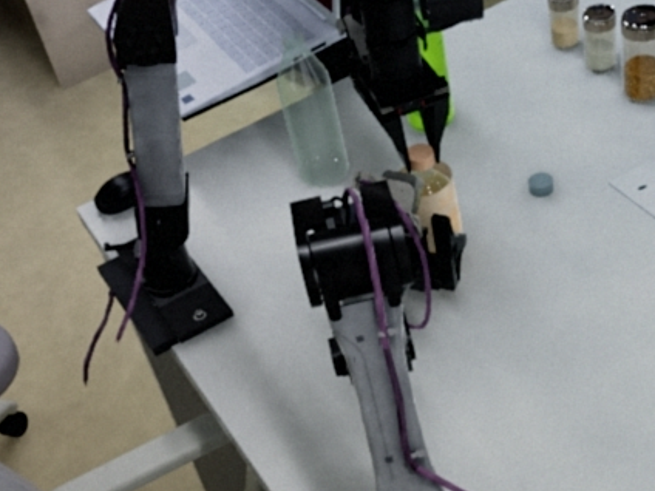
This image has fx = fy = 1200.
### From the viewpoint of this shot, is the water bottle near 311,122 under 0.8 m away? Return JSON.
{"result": false}

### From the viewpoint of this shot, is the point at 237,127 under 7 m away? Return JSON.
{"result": true}

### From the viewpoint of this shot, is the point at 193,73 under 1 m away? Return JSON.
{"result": false}

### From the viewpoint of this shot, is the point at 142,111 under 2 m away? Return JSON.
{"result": true}

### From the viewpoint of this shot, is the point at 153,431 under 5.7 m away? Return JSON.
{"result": true}

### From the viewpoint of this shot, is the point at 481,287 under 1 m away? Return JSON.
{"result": false}

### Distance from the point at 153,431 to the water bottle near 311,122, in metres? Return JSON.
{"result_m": 1.02}

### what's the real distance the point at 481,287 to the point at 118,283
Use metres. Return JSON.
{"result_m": 0.46}

